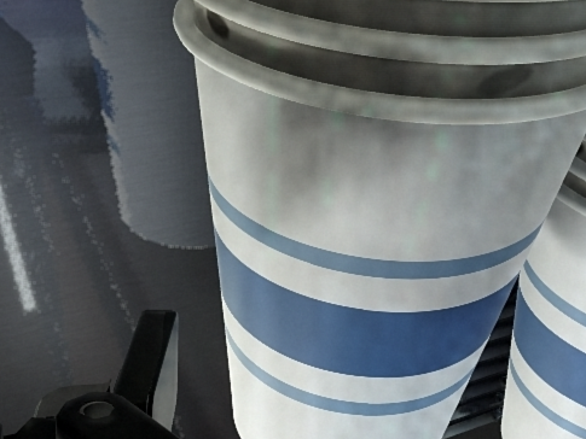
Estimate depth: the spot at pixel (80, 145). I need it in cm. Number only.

20.5

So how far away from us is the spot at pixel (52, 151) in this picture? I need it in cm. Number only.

20.2

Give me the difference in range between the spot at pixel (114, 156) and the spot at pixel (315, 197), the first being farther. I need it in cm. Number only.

7.2

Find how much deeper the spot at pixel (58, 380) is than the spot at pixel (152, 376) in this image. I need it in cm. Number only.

12.0

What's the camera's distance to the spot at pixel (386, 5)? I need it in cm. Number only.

11.7

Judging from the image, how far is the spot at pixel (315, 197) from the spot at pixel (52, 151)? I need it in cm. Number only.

9.4

